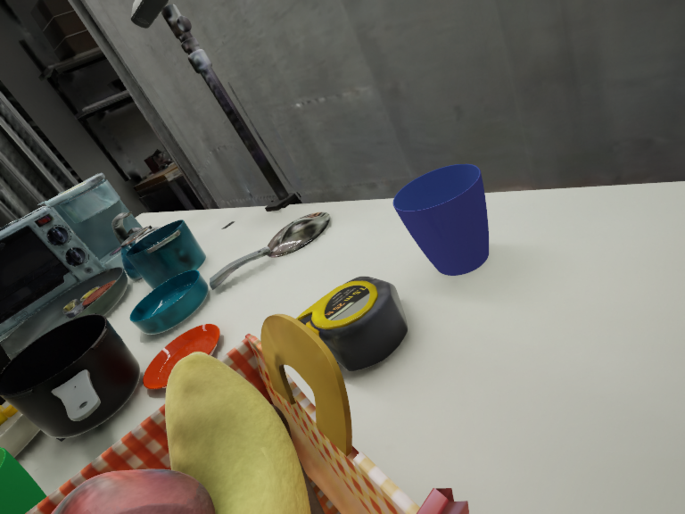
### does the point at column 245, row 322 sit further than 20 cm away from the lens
Yep

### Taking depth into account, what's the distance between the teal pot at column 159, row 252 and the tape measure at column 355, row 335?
Approx. 49.0 cm

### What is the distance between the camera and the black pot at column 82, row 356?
Approx. 39.6 cm

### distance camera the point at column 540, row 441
Approx. 21.6 cm

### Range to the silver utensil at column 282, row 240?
Approx. 61.5 cm

